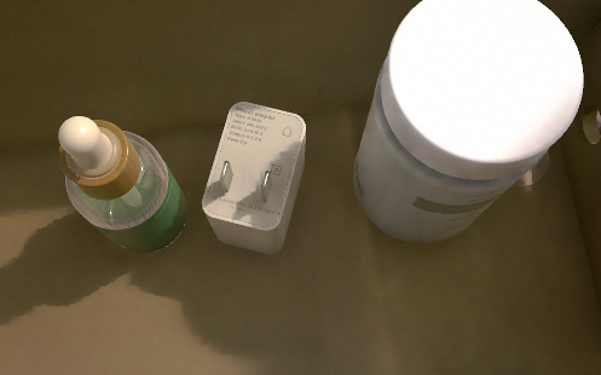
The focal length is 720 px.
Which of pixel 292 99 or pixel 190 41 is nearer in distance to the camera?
pixel 190 41

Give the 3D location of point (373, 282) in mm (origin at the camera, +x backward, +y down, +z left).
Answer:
(-266, 35, -27)

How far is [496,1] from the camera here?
184 mm

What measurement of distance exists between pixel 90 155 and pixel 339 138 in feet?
0.38

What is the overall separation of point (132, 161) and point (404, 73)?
80 millimetres

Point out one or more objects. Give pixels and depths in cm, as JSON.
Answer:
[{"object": "green dropper bottle", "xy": [161, 214], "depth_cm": 23.3}, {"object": "white charger plug", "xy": [233, 208], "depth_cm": 22.8}]

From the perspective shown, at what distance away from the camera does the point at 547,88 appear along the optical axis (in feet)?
0.58

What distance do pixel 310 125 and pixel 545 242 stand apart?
0.327 ft

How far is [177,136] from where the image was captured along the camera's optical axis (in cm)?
28.0

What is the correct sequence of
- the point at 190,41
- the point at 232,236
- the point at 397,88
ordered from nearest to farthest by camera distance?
1. the point at 397,88
2. the point at 190,41
3. the point at 232,236

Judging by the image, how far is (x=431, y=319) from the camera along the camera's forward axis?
0.26 meters

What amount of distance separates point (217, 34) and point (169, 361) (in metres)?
0.12

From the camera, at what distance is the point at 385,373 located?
258mm

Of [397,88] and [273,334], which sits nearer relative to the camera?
[397,88]

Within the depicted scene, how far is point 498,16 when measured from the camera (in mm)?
183

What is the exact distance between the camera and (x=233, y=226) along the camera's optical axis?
0.762ft

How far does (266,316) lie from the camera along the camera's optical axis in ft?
0.86

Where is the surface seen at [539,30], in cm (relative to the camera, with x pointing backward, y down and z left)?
(-18.2, -4.0, -6.0)
